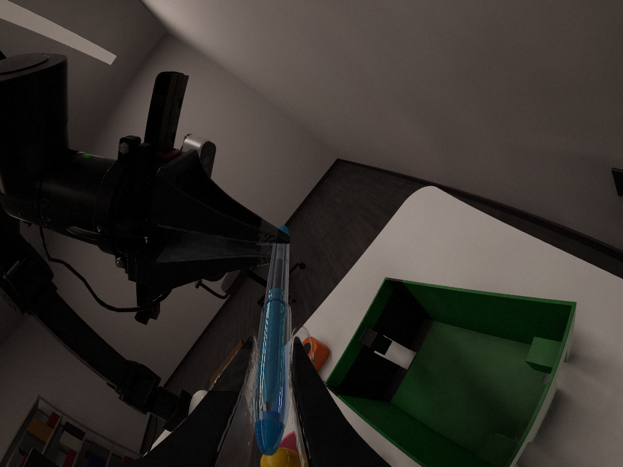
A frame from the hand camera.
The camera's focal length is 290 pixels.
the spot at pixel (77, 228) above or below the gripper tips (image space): above
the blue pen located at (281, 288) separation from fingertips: 3.1 cm
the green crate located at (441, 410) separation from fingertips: 19.6 cm
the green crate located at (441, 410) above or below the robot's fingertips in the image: below
